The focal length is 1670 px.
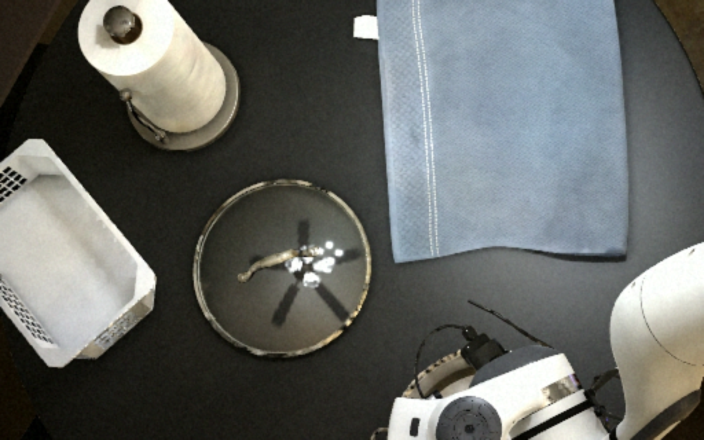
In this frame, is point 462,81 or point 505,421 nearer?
point 505,421

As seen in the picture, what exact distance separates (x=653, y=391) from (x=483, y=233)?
2.267ft

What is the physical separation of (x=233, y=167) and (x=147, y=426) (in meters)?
0.387

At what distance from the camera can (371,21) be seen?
2406 mm

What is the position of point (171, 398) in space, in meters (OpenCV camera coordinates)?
(-0.253, 0.249, 2.340)

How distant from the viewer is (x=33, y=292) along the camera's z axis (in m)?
2.401

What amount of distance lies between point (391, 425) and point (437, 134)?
1.864ft

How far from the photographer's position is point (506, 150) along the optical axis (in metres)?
2.338

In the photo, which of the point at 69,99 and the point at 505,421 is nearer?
the point at 505,421

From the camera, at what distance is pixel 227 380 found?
7.655 ft

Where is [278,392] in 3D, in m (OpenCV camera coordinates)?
(-0.102, 0.239, 2.319)

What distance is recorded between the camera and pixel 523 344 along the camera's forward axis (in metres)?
2.282

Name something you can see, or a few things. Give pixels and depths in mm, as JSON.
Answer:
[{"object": "blue towel", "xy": [464, 99], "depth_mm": 2363}, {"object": "glass lid", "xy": [252, 278], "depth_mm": 2326}, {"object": "paper towel holder", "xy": [227, 116], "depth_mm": 2401}, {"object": "white plastic basket", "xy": [84, 289], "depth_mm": 2390}]

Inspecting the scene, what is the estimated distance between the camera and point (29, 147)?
2.341 meters

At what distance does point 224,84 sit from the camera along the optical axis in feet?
7.874

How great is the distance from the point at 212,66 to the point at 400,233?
351 mm

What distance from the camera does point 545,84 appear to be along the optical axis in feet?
7.709

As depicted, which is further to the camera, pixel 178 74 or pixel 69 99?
pixel 69 99
